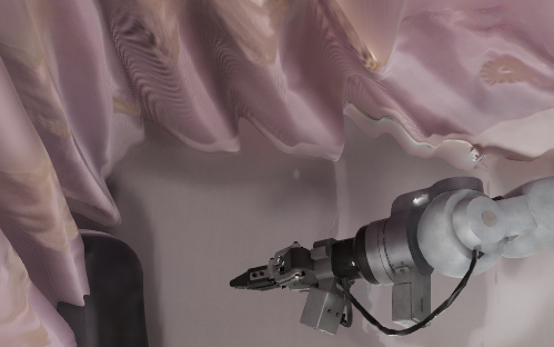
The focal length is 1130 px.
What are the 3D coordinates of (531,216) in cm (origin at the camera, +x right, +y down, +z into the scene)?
(27.7, 4.7, 122.8)

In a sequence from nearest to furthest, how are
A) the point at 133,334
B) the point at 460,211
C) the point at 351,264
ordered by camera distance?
1. the point at 460,211
2. the point at 351,264
3. the point at 133,334

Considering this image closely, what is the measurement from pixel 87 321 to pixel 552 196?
58.1 centimetres

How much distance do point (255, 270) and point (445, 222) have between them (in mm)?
261

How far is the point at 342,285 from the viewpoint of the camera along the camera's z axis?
4.234ft

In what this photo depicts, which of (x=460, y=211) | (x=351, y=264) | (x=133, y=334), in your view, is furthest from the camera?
(x=133, y=334)

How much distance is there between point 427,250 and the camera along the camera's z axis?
3.996 ft

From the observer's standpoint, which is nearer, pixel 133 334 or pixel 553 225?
pixel 553 225

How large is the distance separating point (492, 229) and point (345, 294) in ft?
0.632

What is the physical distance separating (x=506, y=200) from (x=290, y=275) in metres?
0.259

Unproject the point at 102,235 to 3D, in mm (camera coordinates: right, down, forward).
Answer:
(-229, 81, 1483)

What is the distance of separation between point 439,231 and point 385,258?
0.244 feet

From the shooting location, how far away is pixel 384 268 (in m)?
1.246

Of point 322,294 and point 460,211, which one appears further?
point 322,294

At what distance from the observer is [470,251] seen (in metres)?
1.194

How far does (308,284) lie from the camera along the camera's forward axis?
134.2cm

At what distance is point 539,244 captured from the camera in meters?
1.252

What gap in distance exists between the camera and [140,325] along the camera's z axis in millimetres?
1476

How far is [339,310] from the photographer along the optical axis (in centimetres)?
130.1

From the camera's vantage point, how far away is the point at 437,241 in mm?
1201

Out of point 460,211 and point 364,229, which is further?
point 364,229

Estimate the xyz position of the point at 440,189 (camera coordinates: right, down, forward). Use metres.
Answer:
(0.179, 0.018, 1.236)

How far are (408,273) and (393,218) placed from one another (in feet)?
0.210
